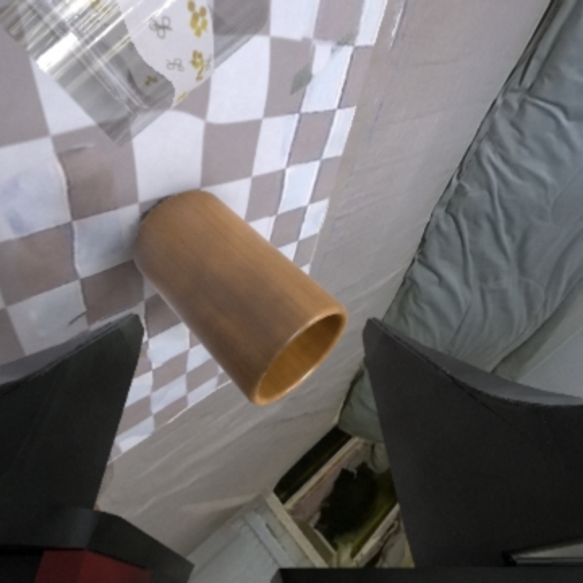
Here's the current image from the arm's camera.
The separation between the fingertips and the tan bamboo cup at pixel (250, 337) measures 0.043 m.
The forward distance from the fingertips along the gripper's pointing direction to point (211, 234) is 0.075 m.
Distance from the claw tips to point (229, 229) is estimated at 0.088 m.
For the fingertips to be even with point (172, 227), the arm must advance 0.082 m.
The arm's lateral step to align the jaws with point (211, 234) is 0.027 m to the left.
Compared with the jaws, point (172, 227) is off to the left.
